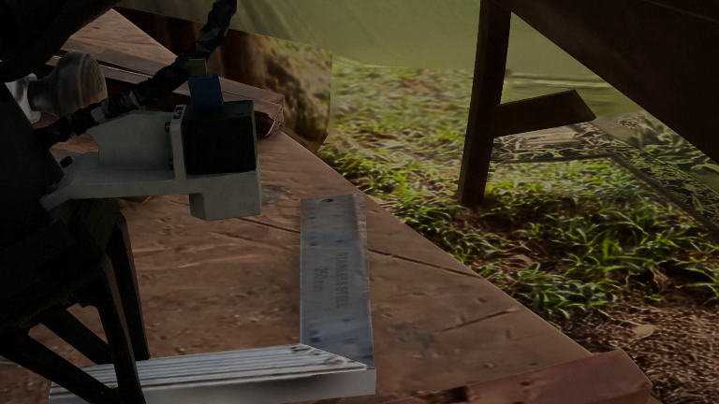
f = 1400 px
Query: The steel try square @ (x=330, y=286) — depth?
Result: ~74.2 centimetres.
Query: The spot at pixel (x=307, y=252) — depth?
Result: ~79.8 centimetres.
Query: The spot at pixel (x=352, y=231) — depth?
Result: ~82.9 centimetres.
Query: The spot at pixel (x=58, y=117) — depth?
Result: ~80.0 centimetres.
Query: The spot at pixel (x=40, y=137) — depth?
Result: ~59.8 centimetres.
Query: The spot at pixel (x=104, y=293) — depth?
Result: ~60.4 centimetres.
